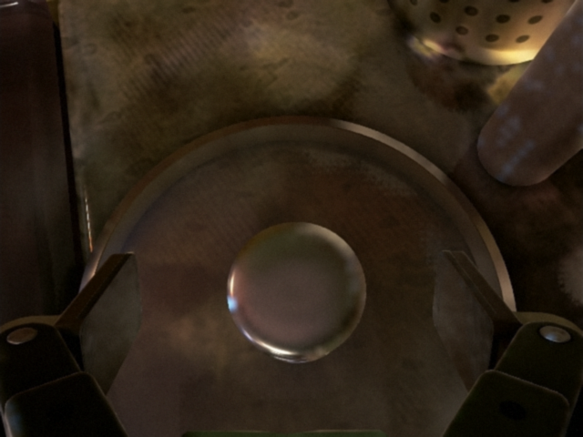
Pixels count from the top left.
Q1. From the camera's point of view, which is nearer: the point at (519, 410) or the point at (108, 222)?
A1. point at (519, 410)

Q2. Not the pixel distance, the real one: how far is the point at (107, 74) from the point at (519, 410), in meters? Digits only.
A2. 0.255

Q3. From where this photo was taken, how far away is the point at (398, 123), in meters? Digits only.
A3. 0.256

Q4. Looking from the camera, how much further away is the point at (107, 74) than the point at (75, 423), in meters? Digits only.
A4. 0.200

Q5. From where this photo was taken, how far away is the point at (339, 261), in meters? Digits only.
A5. 0.169

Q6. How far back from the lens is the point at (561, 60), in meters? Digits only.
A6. 0.172

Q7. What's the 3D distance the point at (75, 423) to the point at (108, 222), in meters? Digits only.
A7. 0.173

